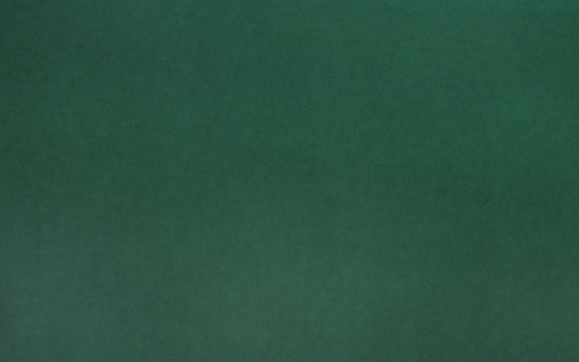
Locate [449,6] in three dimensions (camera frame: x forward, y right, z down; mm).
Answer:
(161, 36, -39)

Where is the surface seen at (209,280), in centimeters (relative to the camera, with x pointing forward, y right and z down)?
(15.3, -1.7, 2.1)

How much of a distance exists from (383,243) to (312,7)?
5.6 cm

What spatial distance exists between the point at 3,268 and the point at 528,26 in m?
0.13

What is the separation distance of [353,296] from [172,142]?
52 mm

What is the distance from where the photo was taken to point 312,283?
15.3 cm

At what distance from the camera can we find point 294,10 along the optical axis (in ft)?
0.53

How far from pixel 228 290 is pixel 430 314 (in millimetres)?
44

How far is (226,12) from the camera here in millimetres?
161

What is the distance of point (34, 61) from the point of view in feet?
0.52

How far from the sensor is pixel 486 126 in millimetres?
157

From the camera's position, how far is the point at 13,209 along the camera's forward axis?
0.15 metres

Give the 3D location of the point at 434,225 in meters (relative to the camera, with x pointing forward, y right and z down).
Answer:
(0.154, 0.032, 0.010)

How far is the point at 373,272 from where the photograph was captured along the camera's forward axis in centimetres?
15.3

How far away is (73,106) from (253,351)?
67 millimetres

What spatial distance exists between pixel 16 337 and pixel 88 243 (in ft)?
0.08

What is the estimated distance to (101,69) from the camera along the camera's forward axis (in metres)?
0.16

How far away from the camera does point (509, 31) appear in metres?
0.16
